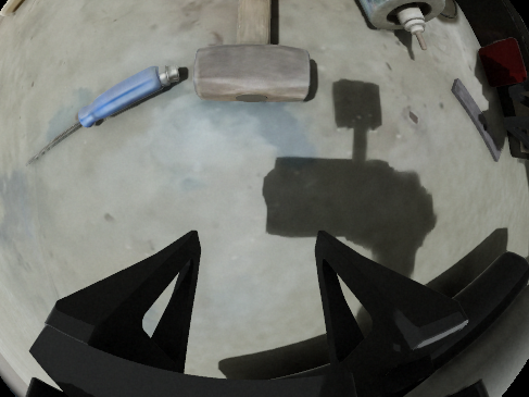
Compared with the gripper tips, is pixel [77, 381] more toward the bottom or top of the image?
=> Bottom
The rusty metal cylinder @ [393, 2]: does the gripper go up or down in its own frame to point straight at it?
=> Up
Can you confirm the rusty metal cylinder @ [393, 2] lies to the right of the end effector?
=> Yes
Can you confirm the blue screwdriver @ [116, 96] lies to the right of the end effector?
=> No
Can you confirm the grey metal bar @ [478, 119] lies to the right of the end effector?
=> Yes
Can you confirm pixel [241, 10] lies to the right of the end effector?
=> No
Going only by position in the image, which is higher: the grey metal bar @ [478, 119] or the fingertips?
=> The grey metal bar @ [478, 119]
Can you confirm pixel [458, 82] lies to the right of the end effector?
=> Yes
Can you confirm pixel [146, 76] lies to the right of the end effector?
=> No
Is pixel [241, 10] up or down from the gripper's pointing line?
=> Up
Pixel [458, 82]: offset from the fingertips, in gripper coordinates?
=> 25.2 cm to the right, 11.5 cm up, 12.9 cm forward
